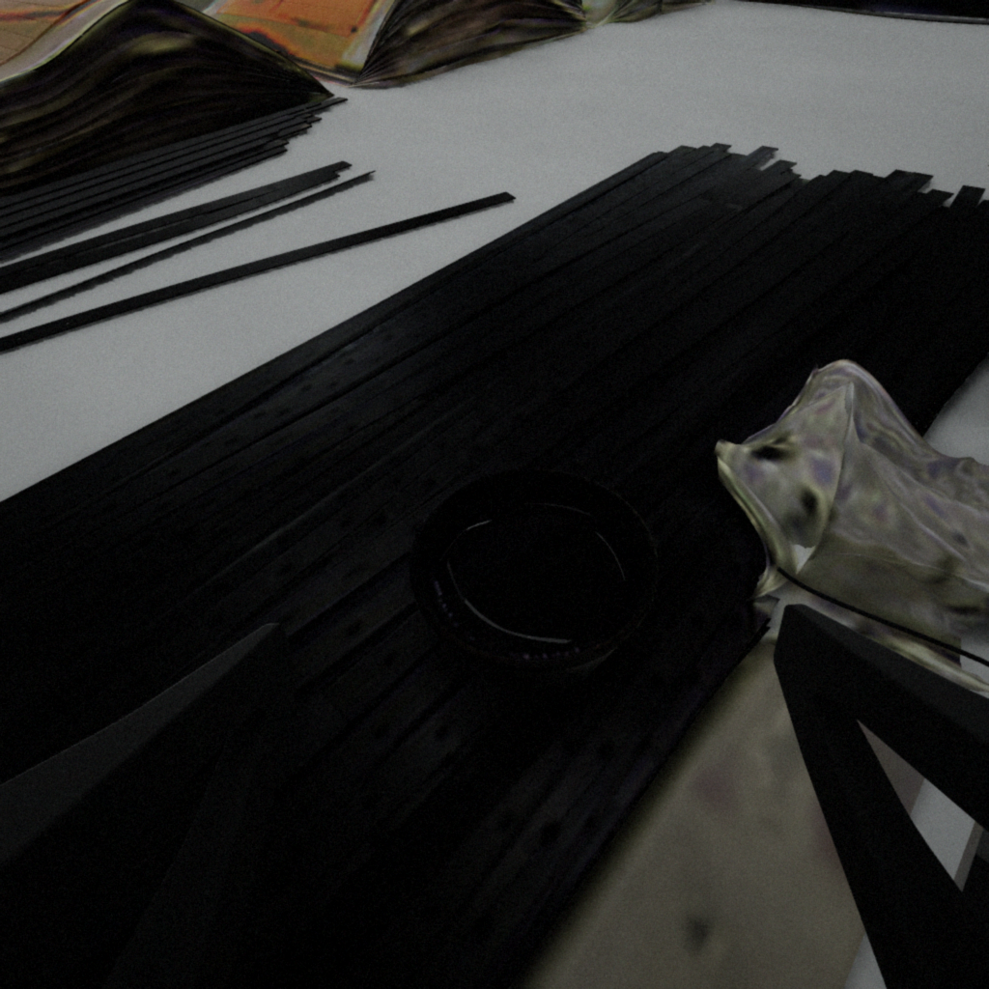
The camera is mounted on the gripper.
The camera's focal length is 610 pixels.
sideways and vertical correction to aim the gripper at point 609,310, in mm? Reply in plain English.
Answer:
The offset is 50 millimetres to the right and 2 millimetres up.
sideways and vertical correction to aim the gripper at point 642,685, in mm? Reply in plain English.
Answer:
The offset is 33 millimetres to the right and 49 millimetres down.
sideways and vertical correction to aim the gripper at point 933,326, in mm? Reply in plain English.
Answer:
The offset is 195 millimetres to the right and 4 millimetres up.
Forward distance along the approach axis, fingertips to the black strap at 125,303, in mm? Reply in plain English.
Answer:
282 millimetres.
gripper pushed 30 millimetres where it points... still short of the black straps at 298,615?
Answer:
Yes.
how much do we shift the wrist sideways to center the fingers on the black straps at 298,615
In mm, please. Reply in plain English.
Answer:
Just about 70 millimetres to the left.
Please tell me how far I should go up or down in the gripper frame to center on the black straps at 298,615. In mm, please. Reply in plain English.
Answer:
The up/down move of the end effector in its own frame that lines it up with the black straps at 298,615 is 53 millimetres down.
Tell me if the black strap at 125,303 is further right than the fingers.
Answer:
No.
